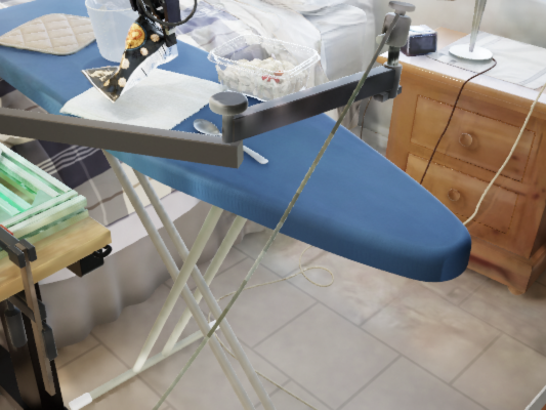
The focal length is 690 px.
When the table lamp at 460,54 and the clear plastic box at 248,49 are compared by distance to the camera, the closer is the clear plastic box.
The range from the camera to the black packet at 133,71 is 1.24 m.
In camera coordinates, the beige quilted pot holder at 67,29 has a depth of 1.58 m.
In this image, the depth of the point at 542,290 is roughly 2.27 m.
